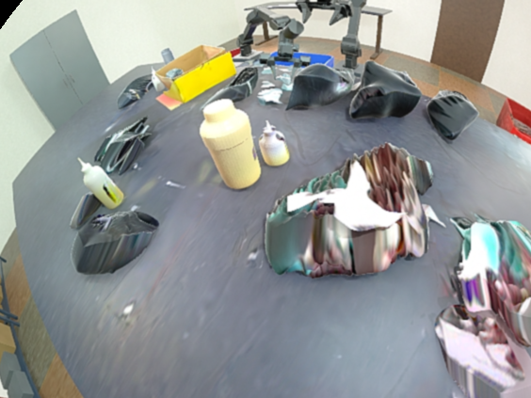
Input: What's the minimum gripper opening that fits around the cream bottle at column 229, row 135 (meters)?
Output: 0.091
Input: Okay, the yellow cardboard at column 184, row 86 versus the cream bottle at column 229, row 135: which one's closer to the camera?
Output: cream bottle
